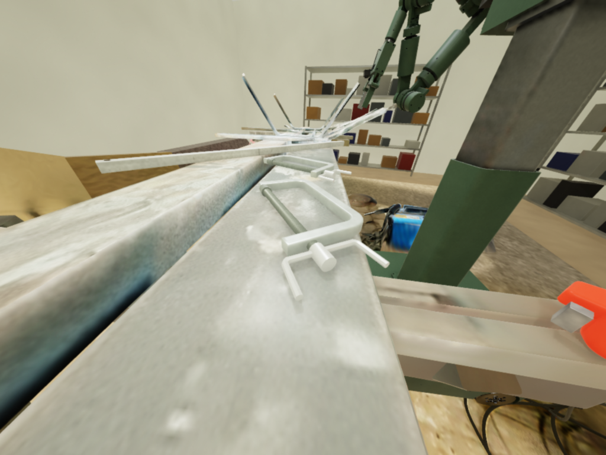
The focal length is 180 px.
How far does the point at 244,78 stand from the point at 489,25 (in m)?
0.650

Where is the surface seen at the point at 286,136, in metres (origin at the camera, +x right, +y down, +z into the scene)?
(-0.053, -0.294, 0.572)

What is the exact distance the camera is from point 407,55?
69.1 centimetres

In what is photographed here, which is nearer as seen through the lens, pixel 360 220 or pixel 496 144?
pixel 360 220

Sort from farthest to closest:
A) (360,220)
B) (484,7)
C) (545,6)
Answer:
(484,7)
(545,6)
(360,220)

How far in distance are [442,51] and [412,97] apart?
167 mm

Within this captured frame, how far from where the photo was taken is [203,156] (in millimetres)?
273

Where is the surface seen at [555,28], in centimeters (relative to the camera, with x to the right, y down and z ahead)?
(47.5, -37.3, 33.2)

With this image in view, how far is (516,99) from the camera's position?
39.0 centimetres

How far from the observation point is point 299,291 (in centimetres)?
7.0

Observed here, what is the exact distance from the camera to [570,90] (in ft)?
1.187

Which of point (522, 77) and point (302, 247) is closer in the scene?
point (302, 247)

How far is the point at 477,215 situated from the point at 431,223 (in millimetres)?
128

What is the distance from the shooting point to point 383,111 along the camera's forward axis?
54.4cm

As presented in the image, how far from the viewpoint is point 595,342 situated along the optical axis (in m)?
0.097

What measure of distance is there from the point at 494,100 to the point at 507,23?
0.161m

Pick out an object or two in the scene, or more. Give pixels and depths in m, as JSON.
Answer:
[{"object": "grey metal bar", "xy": [188, 158], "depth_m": 0.260}, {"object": "grey metal rail", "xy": [275, 138], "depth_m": 0.561}]

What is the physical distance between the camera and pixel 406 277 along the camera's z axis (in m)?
0.755
